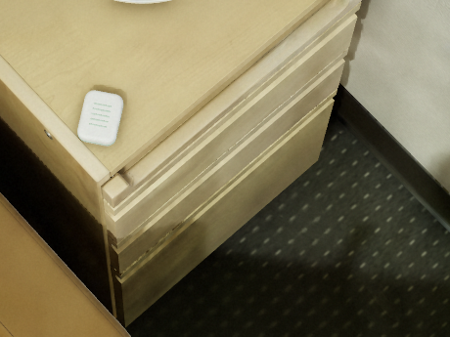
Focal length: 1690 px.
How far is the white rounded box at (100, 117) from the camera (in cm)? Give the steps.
True size ≈ 5.8 cm
Edge pixels: (94, 143), (106, 92)
Apparent size = √((106 - 94)² + (143 - 92)²) = 52 px
Depth = focal length × true size / apparent size = 1690 × 5.8 / 52 = 188.5 cm
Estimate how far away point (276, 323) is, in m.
2.52
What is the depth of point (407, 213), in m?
2.58
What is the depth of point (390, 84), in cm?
237.2
